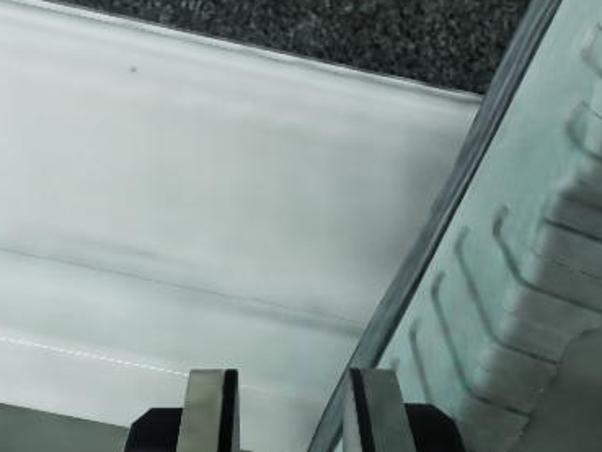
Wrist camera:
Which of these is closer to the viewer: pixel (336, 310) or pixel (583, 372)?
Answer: Pixel (583, 372)
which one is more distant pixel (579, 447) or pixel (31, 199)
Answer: Pixel (31, 199)
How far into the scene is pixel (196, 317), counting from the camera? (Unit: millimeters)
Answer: Roughly 241 mm
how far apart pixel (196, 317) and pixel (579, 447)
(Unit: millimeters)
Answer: Roughly 103 mm
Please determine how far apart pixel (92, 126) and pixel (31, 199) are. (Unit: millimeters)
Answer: Roughly 27 mm
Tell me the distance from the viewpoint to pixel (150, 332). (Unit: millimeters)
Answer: Roughly 234 mm
